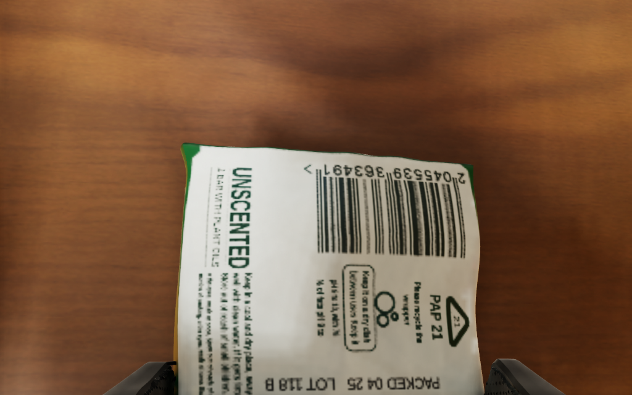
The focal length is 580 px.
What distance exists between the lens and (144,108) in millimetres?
162

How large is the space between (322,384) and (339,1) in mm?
132

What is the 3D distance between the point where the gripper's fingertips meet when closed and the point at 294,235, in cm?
2.7

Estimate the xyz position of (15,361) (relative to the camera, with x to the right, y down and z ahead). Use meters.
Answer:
(-0.071, 0.039, 0.137)

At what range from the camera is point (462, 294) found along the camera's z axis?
0.099 meters

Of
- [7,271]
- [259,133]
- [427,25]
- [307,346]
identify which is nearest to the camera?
[307,346]

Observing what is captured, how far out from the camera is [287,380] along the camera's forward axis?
8.7cm

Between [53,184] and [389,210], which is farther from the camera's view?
[53,184]

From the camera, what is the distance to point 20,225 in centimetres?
14.7

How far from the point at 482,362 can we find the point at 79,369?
10.3 centimetres

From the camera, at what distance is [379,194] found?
101 millimetres

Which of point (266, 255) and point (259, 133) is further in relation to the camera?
point (259, 133)

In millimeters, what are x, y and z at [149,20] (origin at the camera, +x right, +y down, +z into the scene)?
(-49, -52, 170)

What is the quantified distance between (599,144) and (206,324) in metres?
0.146

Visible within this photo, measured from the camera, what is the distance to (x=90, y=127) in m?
0.157

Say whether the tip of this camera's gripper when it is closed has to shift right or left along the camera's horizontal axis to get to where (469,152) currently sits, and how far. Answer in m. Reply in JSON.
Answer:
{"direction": "right", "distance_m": 0.044}

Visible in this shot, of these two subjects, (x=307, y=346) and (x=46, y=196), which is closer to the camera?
(x=307, y=346)

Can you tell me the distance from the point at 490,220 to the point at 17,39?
0.472ft

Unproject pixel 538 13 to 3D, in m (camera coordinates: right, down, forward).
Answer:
(0.075, -0.062, 0.195)

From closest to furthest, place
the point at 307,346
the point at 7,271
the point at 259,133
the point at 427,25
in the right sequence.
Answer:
the point at 307,346 < the point at 7,271 < the point at 259,133 < the point at 427,25

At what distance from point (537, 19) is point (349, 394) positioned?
0.510ft

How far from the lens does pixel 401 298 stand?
0.095 m

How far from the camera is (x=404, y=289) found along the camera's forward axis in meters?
0.095

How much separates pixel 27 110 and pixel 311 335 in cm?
11.1

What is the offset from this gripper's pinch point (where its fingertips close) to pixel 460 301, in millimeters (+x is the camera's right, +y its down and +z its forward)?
(22, -15, 3)

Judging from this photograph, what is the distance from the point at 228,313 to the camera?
0.297ft
